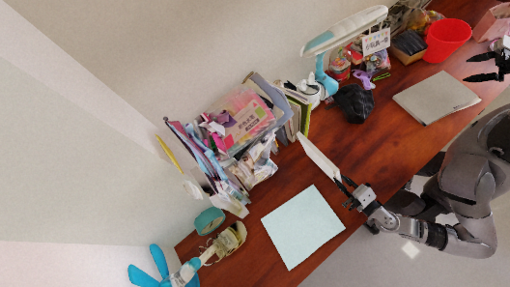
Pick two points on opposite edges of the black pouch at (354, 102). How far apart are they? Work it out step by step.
Physical span: about 16.2 cm
Edge pixels: (336, 92), (370, 112)
Span in pixels = sqrt((370 - 336)^2 + (112 - 92)^2) = 39 px
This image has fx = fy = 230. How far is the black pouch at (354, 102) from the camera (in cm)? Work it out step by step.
Distance from the camera = focal length * physical span / span in pixels = 230 * 16.2 / 39 = 95.5 cm
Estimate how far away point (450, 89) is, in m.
0.89
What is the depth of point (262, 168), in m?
0.78
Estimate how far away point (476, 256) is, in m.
0.54
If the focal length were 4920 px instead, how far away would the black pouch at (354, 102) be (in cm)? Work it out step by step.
Distance from the camera = focal length * physical span / span in pixels = 4920 * 16.2 / 39 = 2043.7 cm
